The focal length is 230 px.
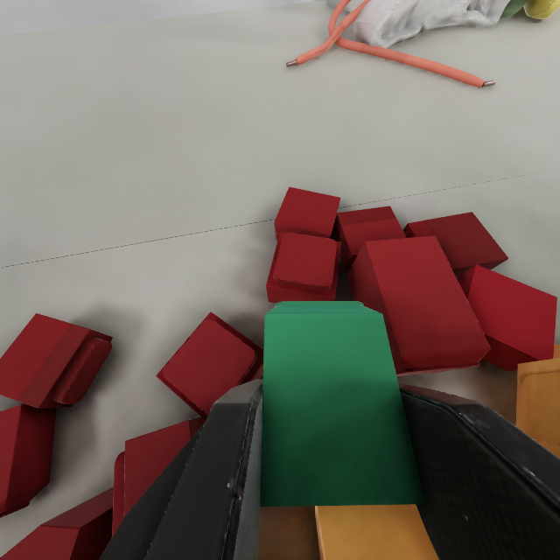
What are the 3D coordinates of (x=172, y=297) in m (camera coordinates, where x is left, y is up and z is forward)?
(0.058, -0.009, 0.124)

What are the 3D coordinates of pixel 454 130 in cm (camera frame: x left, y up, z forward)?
(-14.3, 12.2, 18.8)

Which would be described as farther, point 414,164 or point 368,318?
point 414,164

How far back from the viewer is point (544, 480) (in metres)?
0.026

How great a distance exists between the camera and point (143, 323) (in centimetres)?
11.8

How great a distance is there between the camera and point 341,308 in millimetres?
63

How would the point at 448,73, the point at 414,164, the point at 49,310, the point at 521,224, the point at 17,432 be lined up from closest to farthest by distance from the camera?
1. the point at 17,432
2. the point at 49,310
3. the point at 521,224
4. the point at 414,164
5. the point at 448,73

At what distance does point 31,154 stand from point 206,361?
23.7 cm

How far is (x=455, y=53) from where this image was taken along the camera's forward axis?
0.252 m

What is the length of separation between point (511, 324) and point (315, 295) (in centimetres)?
7.7

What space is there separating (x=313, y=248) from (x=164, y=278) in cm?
8.5

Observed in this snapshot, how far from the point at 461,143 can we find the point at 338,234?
0.474ft

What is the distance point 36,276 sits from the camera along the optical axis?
0.431 feet

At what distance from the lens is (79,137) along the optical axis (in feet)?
0.630

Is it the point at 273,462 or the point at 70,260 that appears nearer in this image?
the point at 273,462

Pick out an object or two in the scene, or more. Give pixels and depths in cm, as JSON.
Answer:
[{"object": "green block", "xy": [328, 390], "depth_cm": 5.2}, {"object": "large red block", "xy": [384, 285], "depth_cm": 9.0}]

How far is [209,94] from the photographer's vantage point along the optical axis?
221mm

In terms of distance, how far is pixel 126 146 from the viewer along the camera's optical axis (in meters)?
0.186
